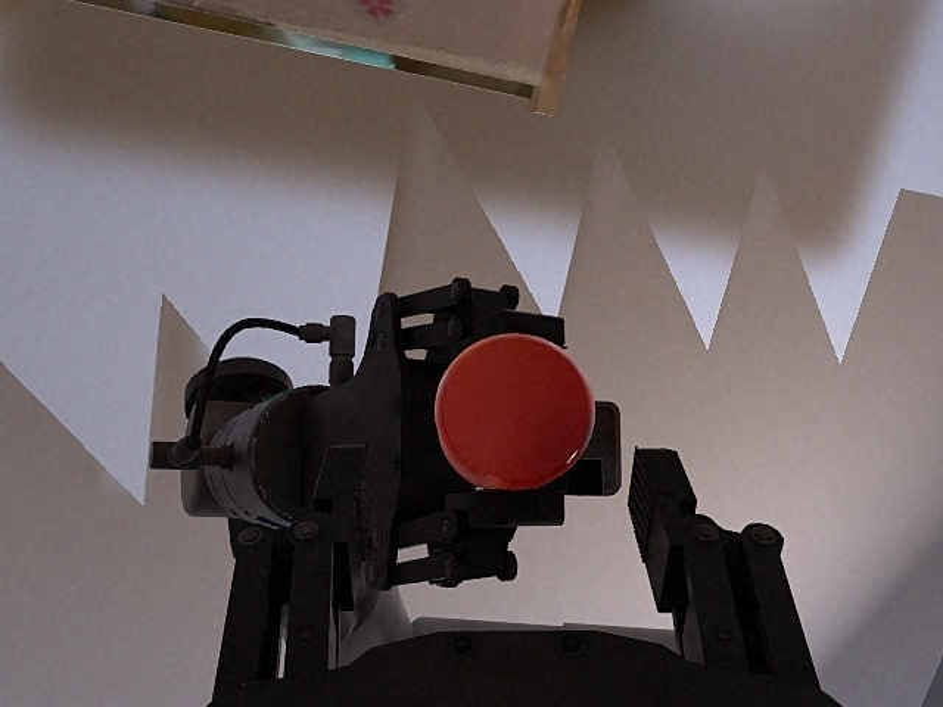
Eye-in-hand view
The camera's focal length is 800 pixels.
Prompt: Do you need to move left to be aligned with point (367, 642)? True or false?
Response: true

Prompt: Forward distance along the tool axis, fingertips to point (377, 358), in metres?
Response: 0.077 metres

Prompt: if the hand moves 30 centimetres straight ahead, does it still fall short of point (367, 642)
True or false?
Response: false

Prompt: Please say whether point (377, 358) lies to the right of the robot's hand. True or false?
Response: false

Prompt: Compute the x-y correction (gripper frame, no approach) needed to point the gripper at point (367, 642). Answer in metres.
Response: left by 0.075 metres / down by 0.338 metres

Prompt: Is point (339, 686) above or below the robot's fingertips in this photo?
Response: below

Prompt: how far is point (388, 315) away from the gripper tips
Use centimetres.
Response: 8.6 centimetres

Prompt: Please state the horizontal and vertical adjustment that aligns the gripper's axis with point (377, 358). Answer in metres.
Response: left by 0.035 metres / down by 0.019 metres

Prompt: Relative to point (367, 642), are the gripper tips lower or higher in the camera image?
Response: higher

